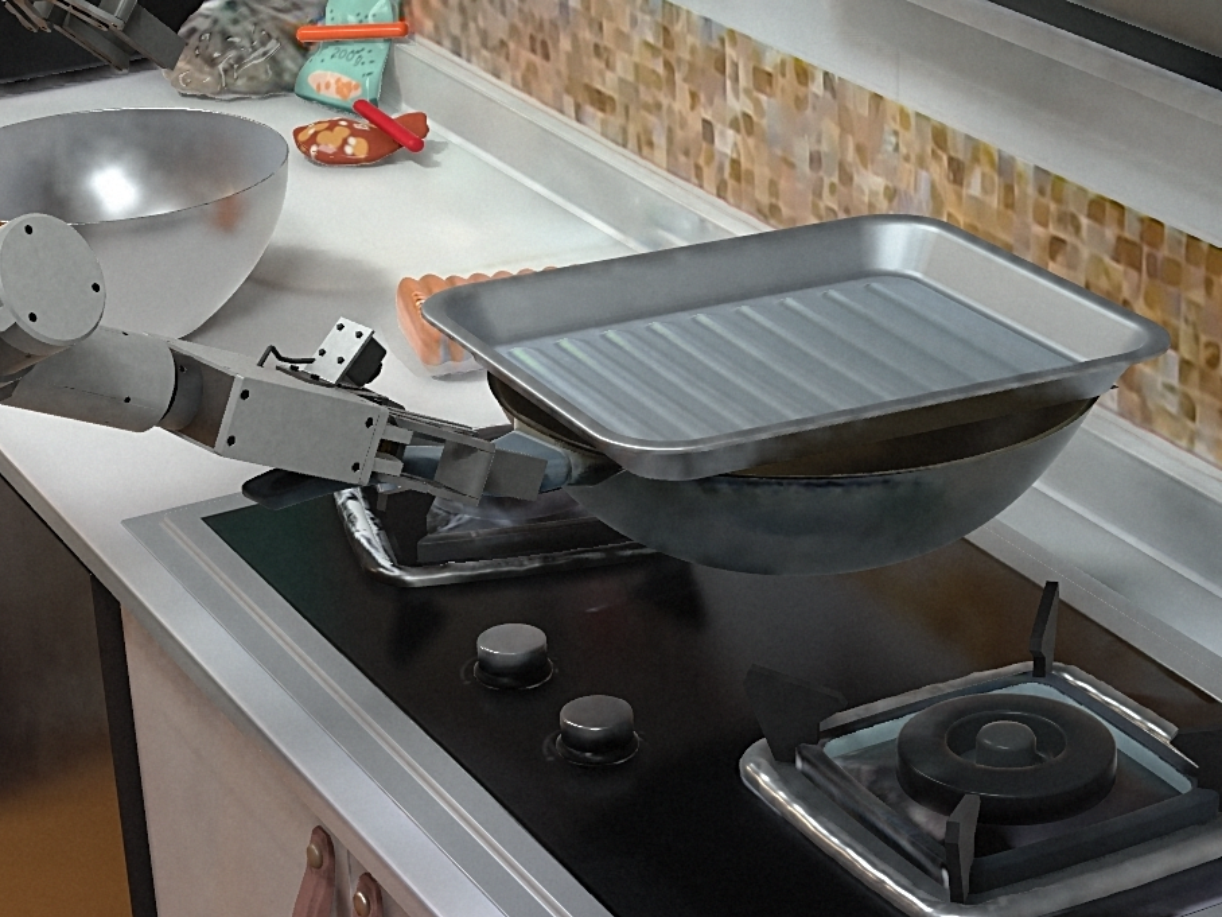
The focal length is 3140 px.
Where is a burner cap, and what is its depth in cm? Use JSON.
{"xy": [1057, 749], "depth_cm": 171.5}
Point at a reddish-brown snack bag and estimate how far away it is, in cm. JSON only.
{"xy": [330, 147], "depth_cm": 276.3}
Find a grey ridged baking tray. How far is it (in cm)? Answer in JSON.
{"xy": [887, 348], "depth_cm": 179.4}
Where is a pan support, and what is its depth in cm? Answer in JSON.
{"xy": [789, 702], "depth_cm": 173.0}
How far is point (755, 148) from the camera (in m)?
2.372
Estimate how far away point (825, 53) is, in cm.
224.5
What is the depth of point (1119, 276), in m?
1.989
